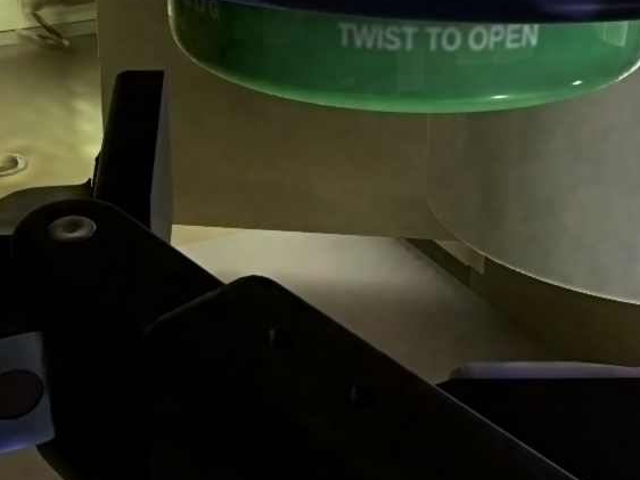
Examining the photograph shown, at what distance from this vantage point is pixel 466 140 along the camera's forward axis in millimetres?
295

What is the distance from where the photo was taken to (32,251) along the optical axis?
4.13 inches

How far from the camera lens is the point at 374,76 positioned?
0.449 feet

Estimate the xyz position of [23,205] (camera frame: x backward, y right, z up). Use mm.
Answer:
(-123, -32, 4)

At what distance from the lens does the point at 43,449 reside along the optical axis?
11.8cm

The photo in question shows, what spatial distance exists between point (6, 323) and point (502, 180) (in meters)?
0.197

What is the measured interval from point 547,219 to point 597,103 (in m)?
0.033

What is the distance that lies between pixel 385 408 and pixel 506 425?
0.013m

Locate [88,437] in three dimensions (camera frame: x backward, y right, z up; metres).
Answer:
(-0.118, -0.024, -0.020)

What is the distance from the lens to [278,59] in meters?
0.140

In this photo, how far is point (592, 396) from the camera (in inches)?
3.73

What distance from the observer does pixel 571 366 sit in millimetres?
99

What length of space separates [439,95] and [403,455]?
0.067 m

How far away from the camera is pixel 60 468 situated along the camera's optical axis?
0.381 ft

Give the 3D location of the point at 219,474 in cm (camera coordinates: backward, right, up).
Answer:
(-9.6, -0.8, -1.9)

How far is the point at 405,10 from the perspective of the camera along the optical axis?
0.376 feet

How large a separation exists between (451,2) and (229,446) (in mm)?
49

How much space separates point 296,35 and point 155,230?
3.1 centimetres
